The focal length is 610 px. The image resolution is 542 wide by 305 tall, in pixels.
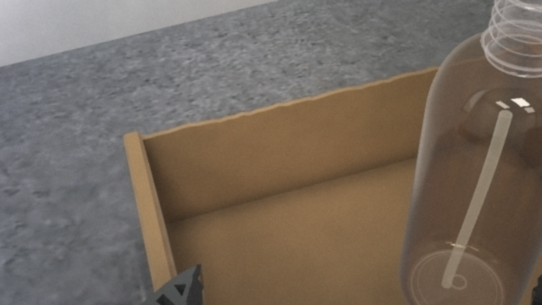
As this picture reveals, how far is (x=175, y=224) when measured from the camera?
0.227m

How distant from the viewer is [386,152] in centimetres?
23.8

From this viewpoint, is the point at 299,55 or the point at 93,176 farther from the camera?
the point at 299,55

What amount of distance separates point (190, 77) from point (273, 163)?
9.2cm

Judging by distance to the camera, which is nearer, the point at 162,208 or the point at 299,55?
the point at 162,208

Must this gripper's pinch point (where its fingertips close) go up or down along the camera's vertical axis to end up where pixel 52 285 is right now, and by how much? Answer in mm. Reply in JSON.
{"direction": "down", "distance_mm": 24}

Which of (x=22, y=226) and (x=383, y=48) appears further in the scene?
(x=383, y=48)

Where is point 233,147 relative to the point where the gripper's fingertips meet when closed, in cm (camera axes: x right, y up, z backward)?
(-1.5, 2.4, -9.4)

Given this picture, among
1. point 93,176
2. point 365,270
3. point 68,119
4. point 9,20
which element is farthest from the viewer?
point 9,20

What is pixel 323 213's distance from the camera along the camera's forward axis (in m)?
0.227

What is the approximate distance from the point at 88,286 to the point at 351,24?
19.0 centimetres

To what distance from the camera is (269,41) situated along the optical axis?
1.035ft

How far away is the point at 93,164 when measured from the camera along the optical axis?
0.840 ft

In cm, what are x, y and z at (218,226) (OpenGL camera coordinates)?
(-1.9, -2.7, -22.5)

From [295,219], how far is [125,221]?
65 mm

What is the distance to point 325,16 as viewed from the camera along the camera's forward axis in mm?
329

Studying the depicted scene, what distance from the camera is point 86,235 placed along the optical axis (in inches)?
9.01

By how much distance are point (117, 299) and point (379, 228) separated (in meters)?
0.095

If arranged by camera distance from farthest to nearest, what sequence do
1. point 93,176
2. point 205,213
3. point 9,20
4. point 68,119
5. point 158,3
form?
point 158,3 → point 9,20 → point 68,119 → point 93,176 → point 205,213

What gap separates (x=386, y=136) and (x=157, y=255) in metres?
0.107

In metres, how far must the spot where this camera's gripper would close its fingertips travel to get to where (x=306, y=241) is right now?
0.102

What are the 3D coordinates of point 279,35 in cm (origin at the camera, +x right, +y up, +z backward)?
(0.4, 6.1, -31.9)

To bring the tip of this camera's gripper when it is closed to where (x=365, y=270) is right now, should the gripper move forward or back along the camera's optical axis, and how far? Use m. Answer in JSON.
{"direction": "forward", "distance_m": 0.090}

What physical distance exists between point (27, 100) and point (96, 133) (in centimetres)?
4.6

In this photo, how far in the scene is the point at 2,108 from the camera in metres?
0.287

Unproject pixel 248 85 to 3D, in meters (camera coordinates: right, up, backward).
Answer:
(-0.011, 0.032, -0.290)

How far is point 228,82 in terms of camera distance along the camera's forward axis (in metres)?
0.292
